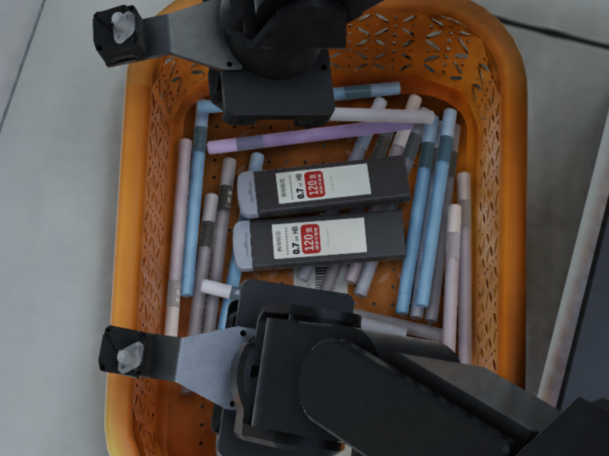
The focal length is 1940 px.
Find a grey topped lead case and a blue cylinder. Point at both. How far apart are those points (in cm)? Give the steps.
Grey topped lead case: at (303, 195), depth ~ 125.6 cm
Blue cylinder: at (187, 270), depth ~ 126.2 cm
Offset in the image plane ~ 8.9 cm
Depth offset = 126.2 - 125.6 = 0.6 cm
Distance = sqrt(offset in the image plane**2 + depth offset**2) = sqrt(8.9**2 + 0.6**2) = 8.9 cm
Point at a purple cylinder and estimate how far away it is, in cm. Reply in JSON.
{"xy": [220, 146], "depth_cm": 128.1}
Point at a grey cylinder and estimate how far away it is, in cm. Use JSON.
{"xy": [193, 321], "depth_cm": 125.4}
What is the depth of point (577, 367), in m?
1.003
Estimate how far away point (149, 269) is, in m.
1.219
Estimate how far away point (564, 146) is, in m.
1.282
